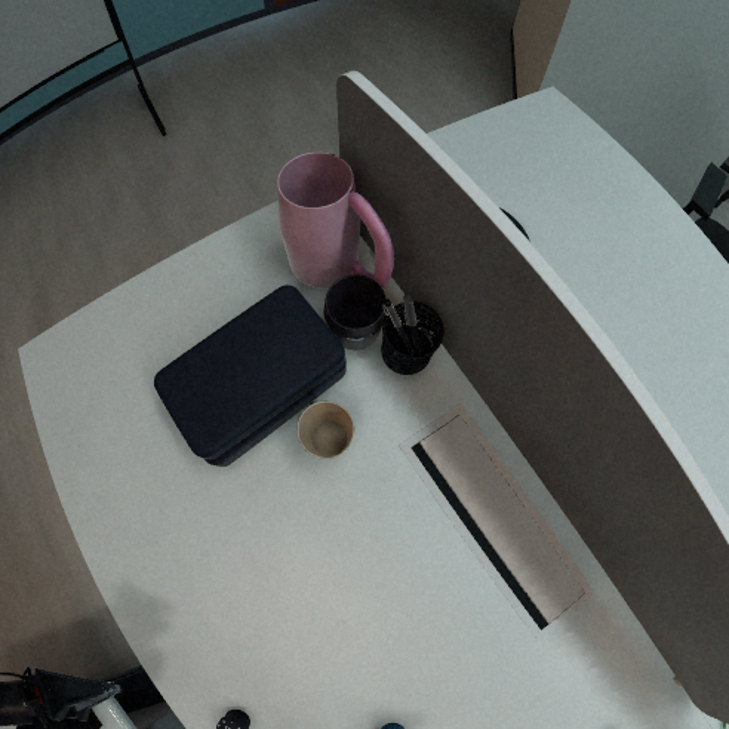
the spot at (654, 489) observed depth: 366 millimeters.
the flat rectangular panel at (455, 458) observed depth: 652 millimeters.
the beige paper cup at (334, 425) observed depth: 658 millimeters.
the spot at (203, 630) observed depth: 561 millimeters.
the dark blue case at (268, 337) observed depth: 613 millimeters.
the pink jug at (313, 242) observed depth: 591 millimeters.
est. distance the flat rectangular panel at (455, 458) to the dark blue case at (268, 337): 331 millimeters.
